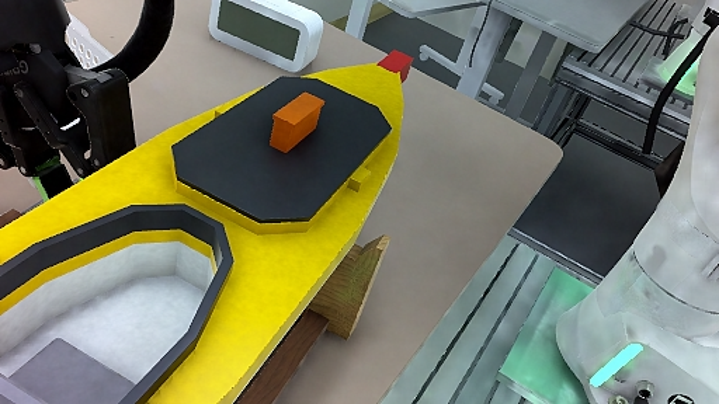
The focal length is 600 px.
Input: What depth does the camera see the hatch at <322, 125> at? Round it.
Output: 0.40 m
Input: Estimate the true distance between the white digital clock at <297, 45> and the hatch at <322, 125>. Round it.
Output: 0.37 m
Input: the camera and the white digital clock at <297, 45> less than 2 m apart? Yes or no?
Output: yes
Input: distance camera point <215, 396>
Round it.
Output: 0.24 m
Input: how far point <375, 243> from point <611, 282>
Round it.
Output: 0.34 m
